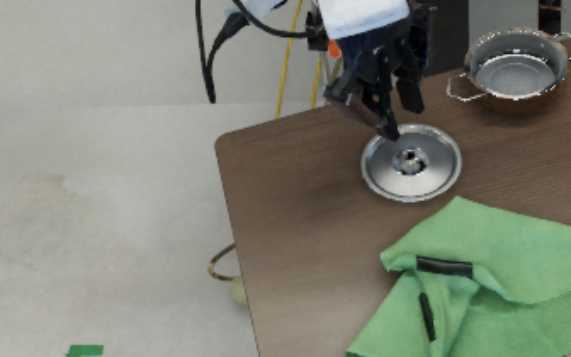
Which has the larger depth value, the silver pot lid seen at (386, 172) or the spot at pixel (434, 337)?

The silver pot lid seen at (386, 172).

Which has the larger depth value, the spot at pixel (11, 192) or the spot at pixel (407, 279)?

The spot at pixel (11, 192).

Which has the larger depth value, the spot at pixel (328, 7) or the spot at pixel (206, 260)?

The spot at pixel (206, 260).

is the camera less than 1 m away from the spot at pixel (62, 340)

No.

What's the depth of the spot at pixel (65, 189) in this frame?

1.92 m.

